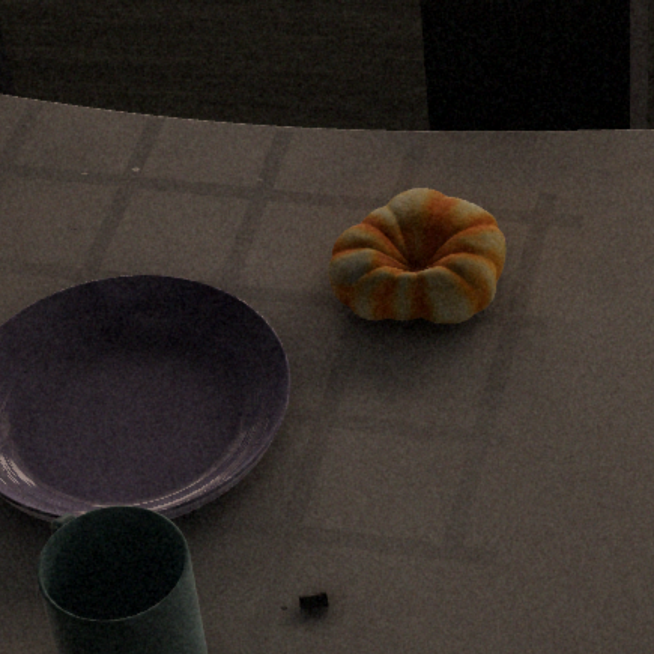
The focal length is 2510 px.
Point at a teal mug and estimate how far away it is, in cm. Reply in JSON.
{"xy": [137, 575], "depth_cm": 131.6}
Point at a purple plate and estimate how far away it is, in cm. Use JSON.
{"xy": [27, 415], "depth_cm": 146.0}
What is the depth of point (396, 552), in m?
1.366
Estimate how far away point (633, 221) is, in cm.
153.3
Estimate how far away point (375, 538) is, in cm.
137.4
